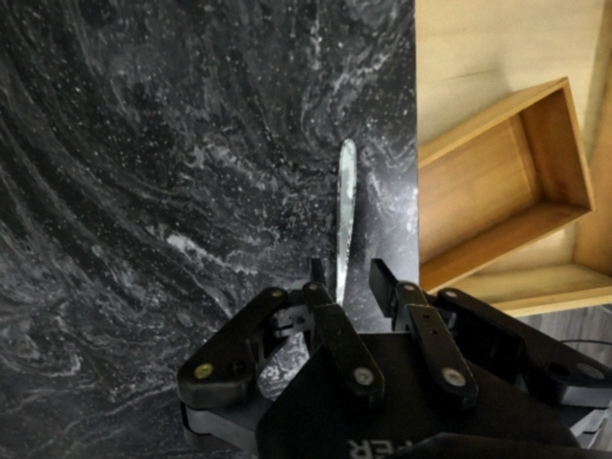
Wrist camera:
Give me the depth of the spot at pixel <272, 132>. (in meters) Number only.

0.153

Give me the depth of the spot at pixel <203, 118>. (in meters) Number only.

0.149

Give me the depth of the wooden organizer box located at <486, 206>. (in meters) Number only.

0.319

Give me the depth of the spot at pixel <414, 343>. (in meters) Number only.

0.086

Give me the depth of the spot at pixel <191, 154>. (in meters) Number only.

0.155

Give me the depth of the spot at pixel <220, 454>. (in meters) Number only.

0.241

